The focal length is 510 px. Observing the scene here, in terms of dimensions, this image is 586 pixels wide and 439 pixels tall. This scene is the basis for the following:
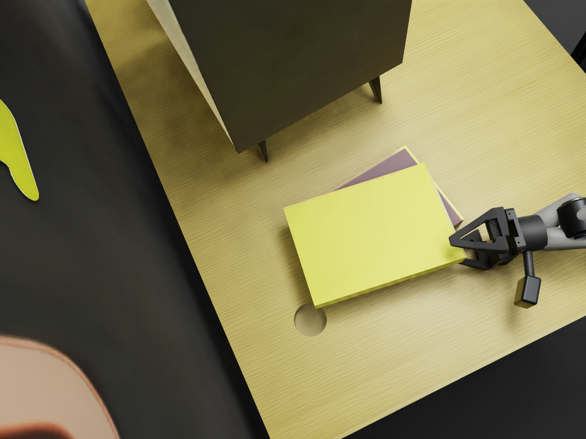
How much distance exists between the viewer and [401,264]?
793mm

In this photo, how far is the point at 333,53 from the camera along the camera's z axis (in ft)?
2.417

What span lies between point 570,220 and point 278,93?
467mm

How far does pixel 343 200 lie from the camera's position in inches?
33.03

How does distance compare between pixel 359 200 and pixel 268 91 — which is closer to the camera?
pixel 268 91

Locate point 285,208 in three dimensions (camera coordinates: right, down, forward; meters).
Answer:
(-0.012, -0.018, 0.845)

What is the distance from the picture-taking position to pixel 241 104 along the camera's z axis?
72.8cm

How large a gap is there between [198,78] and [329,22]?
0.707 feet

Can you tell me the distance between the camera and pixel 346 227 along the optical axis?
0.823m

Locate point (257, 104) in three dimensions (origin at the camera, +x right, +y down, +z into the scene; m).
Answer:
(-0.052, -0.169, 0.747)

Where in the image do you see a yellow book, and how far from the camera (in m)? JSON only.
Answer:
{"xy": [348, 252], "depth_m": 0.809}

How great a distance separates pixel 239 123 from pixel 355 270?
0.946 feet

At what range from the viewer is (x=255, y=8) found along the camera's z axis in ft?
1.920

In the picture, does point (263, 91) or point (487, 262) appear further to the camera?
point (487, 262)

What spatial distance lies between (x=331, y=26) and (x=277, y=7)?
0.357 feet

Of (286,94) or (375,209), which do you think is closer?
(286,94)

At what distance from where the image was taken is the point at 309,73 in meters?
0.748

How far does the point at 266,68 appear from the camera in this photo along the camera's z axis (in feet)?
2.253
